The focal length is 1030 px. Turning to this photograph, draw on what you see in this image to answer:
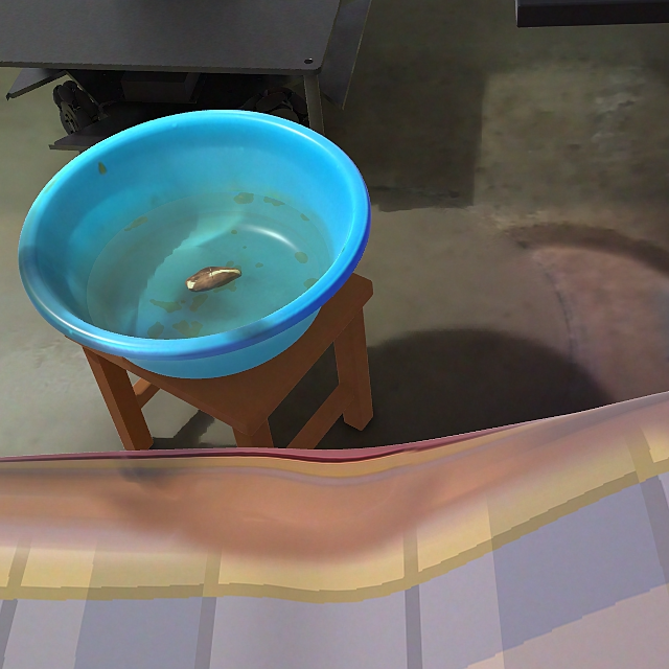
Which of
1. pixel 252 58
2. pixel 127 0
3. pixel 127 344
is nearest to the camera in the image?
pixel 127 344

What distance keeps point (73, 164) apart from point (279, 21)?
0.492 m

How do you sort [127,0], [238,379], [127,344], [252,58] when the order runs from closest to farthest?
[127,344], [238,379], [252,58], [127,0]

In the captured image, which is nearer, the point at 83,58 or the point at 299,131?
the point at 299,131

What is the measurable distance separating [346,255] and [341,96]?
675 millimetres

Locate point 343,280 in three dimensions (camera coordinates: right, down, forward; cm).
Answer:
(0.9, -5.3, 102.3)

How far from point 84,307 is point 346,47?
0.804m

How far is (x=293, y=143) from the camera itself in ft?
3.879

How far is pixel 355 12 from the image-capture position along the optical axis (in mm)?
1794

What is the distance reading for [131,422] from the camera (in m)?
1.326

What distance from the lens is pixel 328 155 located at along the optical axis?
114.6 cm

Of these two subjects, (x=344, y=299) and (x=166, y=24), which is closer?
(x=344, y=299)

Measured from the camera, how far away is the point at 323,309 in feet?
3.840

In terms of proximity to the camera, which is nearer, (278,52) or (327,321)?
(327,321)

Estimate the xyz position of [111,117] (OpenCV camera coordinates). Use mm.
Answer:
(-358, -348, 1654)

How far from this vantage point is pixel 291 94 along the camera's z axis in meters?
1.642

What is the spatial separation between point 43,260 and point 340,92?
70.9 cm

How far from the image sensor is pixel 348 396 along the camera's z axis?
1305 millimetres

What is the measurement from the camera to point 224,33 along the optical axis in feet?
4.946

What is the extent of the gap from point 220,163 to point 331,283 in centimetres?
29.9

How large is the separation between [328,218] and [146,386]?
13.90 inches

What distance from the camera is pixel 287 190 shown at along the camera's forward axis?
3.985ft

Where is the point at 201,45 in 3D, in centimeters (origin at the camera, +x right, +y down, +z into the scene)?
(-19.3, -41.9, 149.3)
